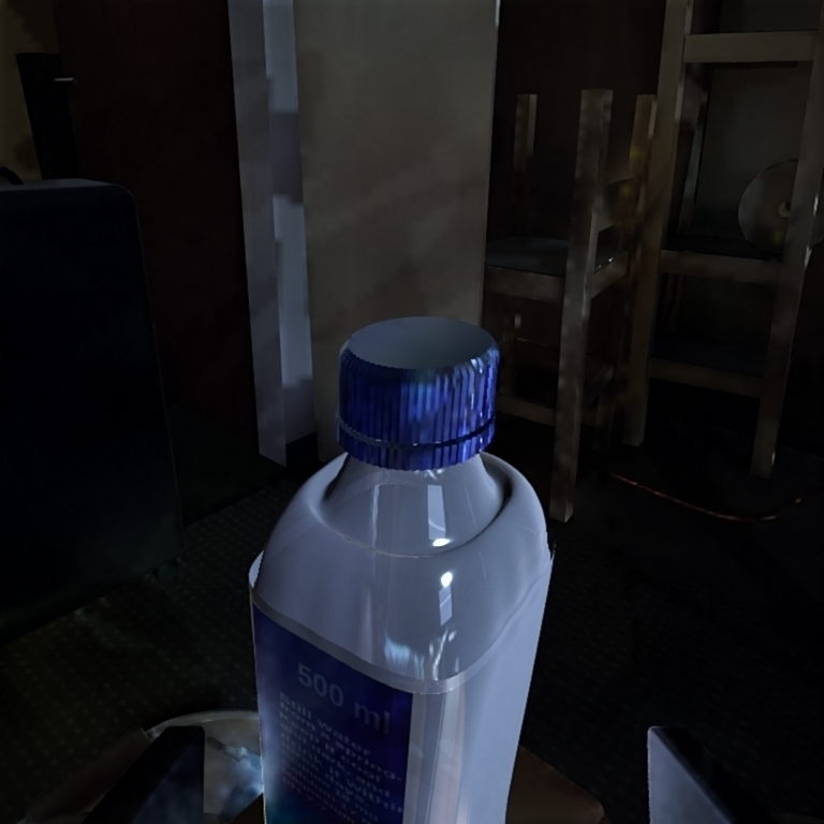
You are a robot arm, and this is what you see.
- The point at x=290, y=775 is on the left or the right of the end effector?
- The answer is left.
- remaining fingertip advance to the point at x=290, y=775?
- Approx. 19mm.
